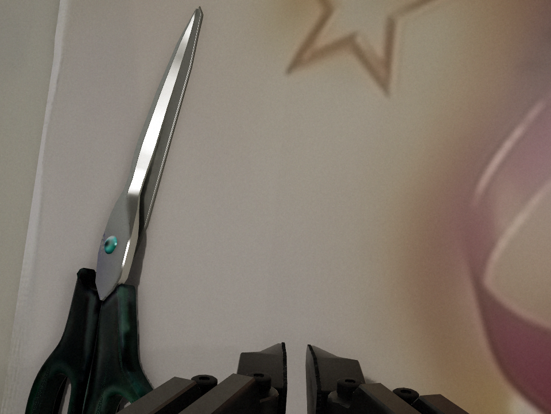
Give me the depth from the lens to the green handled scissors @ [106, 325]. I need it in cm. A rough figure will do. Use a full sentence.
Looking through the camera, the green handled scissors @ [106, 325] is about 30cm away.
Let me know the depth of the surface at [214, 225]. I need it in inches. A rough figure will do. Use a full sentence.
The surface at [214, 225] is at a depth of 12in.
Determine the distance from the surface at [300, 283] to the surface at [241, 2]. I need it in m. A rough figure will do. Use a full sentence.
The distance separating the surface at [300, 283] and the surface at [241, 2] is roughly 0.13m.
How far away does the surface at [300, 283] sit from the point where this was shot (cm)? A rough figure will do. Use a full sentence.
The surface at [300, 283] lies at roughly 27cm from the camera.
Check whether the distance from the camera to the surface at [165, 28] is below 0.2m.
No
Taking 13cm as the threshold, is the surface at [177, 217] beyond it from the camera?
Yes
